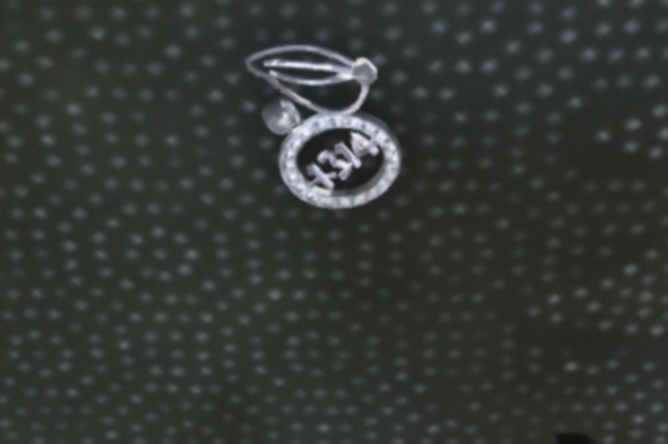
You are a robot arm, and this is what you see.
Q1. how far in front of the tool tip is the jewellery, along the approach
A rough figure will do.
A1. Close to 0.04 m.

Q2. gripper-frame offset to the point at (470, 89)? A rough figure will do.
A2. 0.01 m right, 0.02 m up and 0.04 m forward, relative to the hand.

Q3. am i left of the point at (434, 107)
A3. yep

